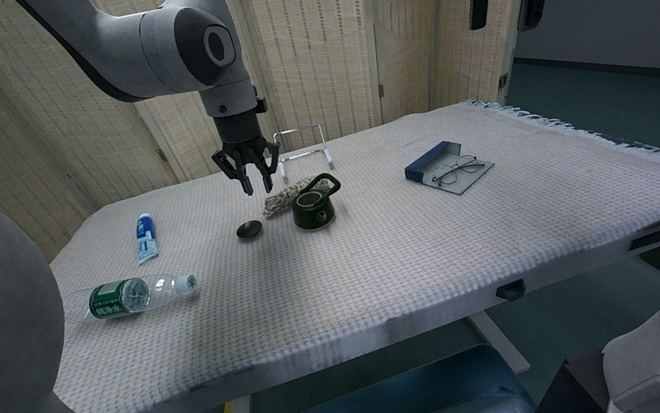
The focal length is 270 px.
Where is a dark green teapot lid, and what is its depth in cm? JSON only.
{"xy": [254, 227], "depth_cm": 62.5}
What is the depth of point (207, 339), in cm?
43.0
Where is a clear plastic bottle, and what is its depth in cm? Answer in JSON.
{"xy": [127, 296], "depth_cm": 47.1}
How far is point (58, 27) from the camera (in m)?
0.30
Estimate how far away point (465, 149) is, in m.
0.76
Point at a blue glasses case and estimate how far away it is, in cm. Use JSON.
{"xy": [427, 164], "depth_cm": 72.4}
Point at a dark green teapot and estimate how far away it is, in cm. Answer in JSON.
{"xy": [306, 210], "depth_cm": 57.4}
